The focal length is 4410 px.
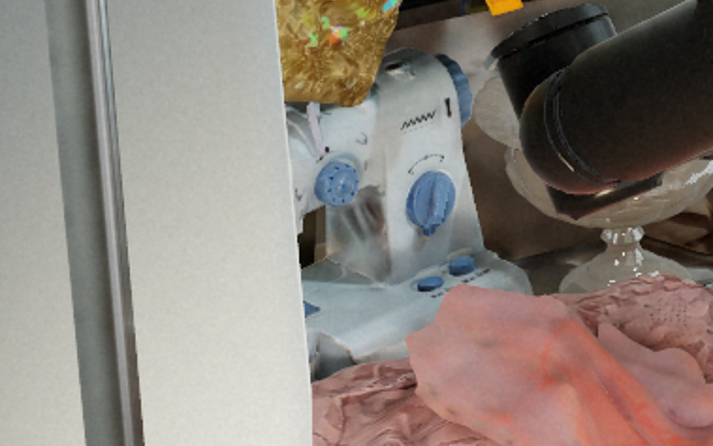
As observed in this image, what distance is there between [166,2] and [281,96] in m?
0.104

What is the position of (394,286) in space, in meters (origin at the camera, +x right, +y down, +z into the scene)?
(0.027, 0.046, 3.158)

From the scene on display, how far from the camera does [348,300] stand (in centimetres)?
314.6

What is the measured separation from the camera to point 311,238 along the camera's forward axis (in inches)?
128.39

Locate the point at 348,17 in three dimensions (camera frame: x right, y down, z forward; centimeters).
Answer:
(-0.5, -13.8, 296.8)

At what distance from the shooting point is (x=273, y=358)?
233.1cm

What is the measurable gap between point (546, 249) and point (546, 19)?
645mm

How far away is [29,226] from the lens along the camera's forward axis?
2221mm

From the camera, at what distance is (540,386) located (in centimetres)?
294.5

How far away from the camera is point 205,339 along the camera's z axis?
7.554 feet

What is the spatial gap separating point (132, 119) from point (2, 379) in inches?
5.86

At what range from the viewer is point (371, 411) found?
9.880 ft

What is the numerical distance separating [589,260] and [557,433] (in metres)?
0.403

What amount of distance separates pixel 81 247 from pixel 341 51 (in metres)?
1.108

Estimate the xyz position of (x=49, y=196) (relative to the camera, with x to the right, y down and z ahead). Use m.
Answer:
(-0.154, -0.013, 2.221)

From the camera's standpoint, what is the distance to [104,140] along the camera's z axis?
1862 mm

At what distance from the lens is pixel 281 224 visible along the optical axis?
2.307 metres
